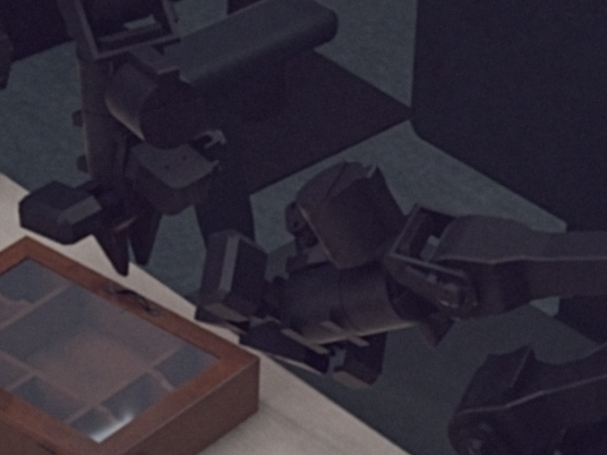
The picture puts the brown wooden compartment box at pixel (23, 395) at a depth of 2.58 m.
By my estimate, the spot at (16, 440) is 2.56 m from the camera.
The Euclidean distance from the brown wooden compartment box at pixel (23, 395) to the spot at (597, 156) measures 0.65 m.
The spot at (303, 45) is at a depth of 3.03 m.
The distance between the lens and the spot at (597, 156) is 2.94 m.
